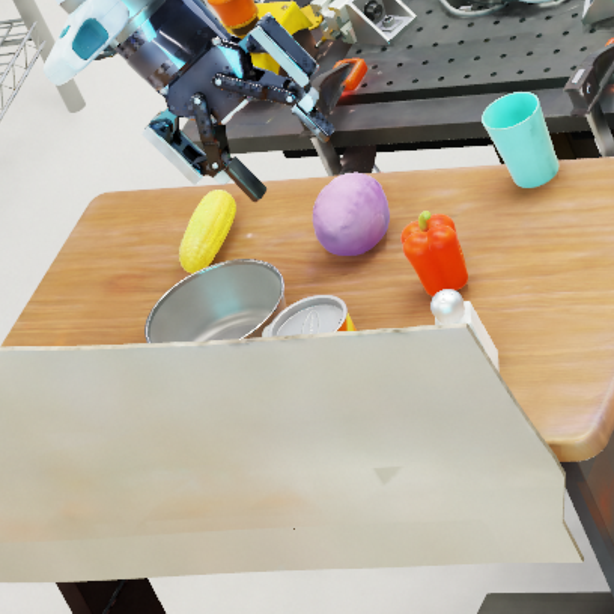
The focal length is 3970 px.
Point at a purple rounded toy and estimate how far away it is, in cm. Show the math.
Location: (339, 212)
Edges: (351, 173), (351, 255)
Size in pixels = 255 - 173 = 82 px
Actual size ≈ 6.7 cm
Distance from the camera = focal length × actual size / size in pixels = 3970 × 6.7 / 82 = 324.4 cm
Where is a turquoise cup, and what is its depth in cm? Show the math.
Location: (516, 125)
Edges: (502, 96), (549, 181)
Size in pixels = √((549 - 502)² + (181 - 96)²) = 97 px
Actual size ≈ 7.8 cm
Distance from the camera = focal length × actual size / size in pixels = 3970 × 7.8 / 97 = 319.2 cm
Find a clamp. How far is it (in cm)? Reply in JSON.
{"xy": [595, 77], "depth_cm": 326.2}
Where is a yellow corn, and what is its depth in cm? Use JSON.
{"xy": [218, 211], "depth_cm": 329.9}
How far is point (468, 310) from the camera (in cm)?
300.5
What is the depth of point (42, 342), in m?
3.287
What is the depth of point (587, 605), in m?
3.870
